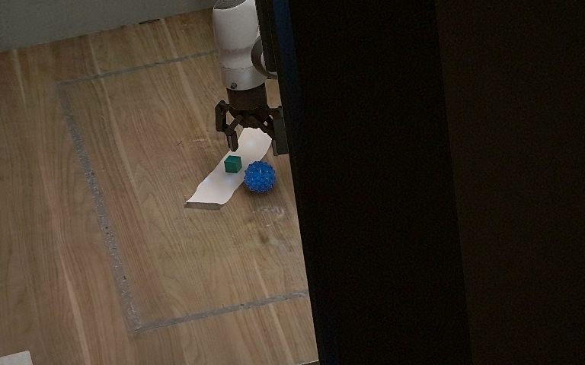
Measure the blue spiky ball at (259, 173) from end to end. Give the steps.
Physical span ≈ 6.3 cm
Opposite edges: (259, 161), (259, 192)
Apparent span = 192 − 161 = 31 px
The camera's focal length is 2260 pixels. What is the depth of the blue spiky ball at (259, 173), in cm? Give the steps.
Distance from the camera = focal length × physical span ÷ apparent span = 2260 × 6.3 ÷ 31 = 459.3 cm
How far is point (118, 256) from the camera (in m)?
4.32
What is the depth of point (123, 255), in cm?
432.6
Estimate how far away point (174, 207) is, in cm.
445.9
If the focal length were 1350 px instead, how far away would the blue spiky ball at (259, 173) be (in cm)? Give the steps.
Distance from the camera = focal length × physical span ÷ apparent span = 1350 × 6.3 ÷ 31 = 274.4 cm
